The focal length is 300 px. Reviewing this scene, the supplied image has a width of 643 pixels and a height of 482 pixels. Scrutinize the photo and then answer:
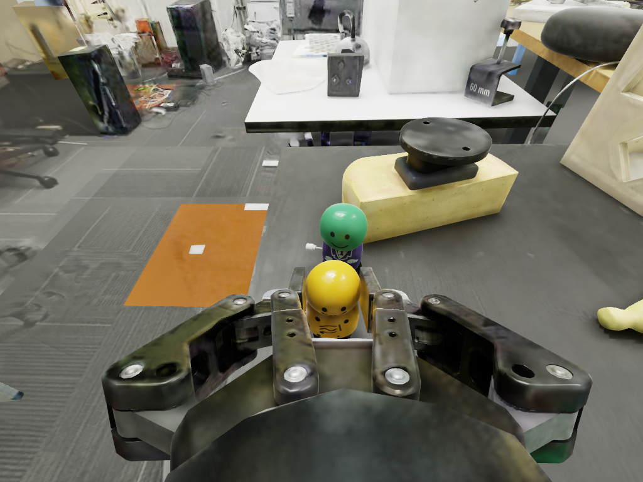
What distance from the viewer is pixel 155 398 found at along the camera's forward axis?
80mm

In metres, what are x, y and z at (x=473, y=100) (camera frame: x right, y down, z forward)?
(0.361, -0.335, 0.711)

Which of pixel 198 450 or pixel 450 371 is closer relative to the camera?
pixel 198 450

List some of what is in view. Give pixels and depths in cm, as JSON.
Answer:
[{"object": "yellow wind-up toy", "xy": [333, 303], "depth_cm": 15.3}, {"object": "flat white bag", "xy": [299, 75], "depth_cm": 87.3}, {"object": "dark clamp", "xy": [491, 74], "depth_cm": 65.0}, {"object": "yellow block", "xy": [466, 171], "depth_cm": 24.5}]

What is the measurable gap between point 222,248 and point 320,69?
80.7 cm

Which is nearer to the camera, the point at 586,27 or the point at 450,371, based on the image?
the point at 450,371

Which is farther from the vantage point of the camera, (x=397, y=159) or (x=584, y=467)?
(x=397, y=159)

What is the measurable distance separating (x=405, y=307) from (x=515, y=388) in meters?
0.06

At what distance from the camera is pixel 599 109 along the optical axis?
0.991ft

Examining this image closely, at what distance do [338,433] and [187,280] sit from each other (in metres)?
1.28

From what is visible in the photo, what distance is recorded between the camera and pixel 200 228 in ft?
4.63

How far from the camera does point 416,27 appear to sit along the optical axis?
65.8 cm

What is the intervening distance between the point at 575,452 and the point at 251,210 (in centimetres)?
144.7

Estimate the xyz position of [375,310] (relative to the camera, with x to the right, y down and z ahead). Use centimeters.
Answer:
(1.9, 2.5, 10.8)

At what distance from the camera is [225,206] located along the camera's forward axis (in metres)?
1.52

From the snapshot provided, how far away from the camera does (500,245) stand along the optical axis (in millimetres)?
261

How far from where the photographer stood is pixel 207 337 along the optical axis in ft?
0.35

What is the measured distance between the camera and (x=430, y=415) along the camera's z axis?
4.1cm
